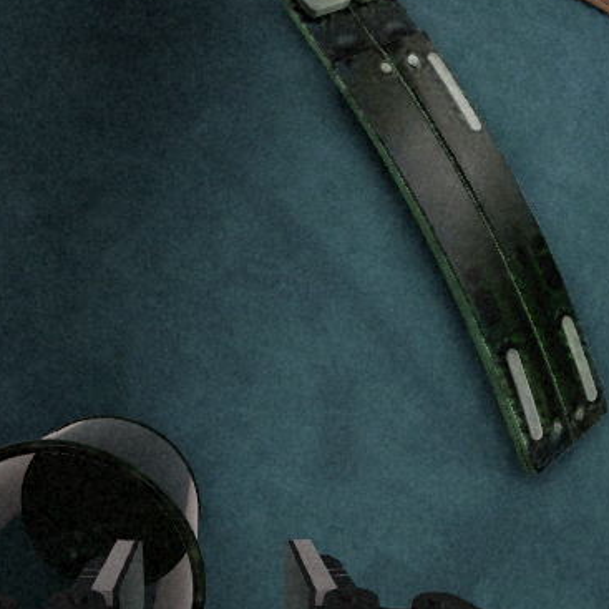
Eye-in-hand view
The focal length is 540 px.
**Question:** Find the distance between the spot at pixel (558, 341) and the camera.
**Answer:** 255 millimetres.

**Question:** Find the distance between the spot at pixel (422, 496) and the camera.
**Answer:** 249 millimetres.

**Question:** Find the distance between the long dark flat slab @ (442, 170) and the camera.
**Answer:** 252 millimetres.

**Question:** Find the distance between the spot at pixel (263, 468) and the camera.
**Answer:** 237 millimetres.

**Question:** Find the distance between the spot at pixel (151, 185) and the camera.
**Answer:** 241 millimetres.

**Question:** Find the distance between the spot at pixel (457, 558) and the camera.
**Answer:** 250 millimetres.

